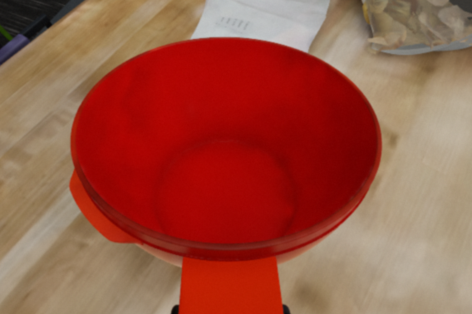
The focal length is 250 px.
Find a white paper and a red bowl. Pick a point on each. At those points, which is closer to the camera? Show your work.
White paper: pixel (238, 22), depth ≈ 31.3 cm
Red bowl: pixel (248, 124), depth ≈ 19.9 cm
Depths: 19.9 < 31.3
Closer: red bowl
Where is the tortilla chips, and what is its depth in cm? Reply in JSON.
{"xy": [388, 38], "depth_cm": 27.8}
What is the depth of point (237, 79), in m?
0.185
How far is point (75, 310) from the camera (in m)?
0.198
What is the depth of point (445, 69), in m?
0.287
